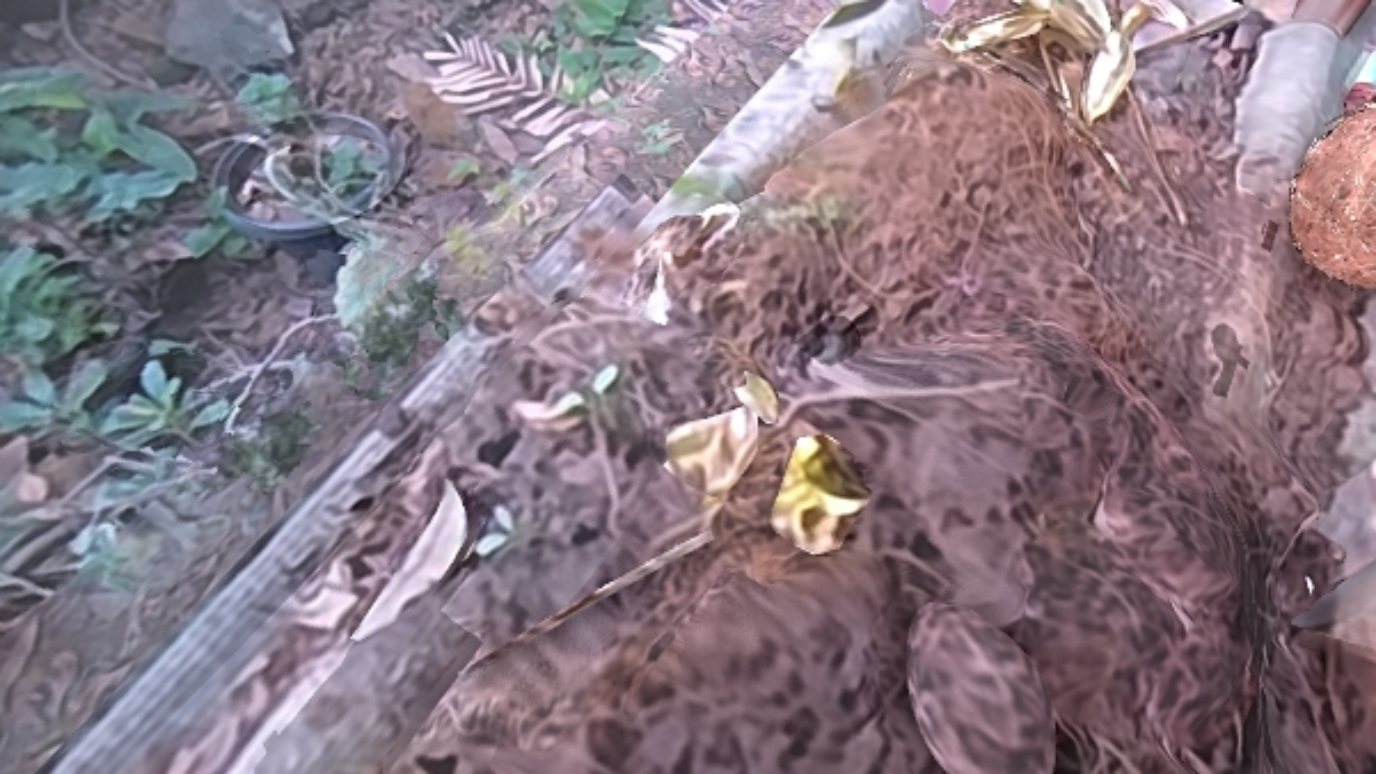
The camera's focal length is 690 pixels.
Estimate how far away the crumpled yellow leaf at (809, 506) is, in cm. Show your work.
Real size ≈ 3.7 cm
Opposite edges: (788, 540), (846, 450)
Size in the image = √((846 − 788)² + (540 − 450)²) = 107 px
Distance from the camera = focal length × real size ÷ size in the image = 690 × 3.7 ÷ 107 = 23.9 cm
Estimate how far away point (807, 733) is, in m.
0.171
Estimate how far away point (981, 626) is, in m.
0.180
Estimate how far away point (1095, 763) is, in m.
0.169
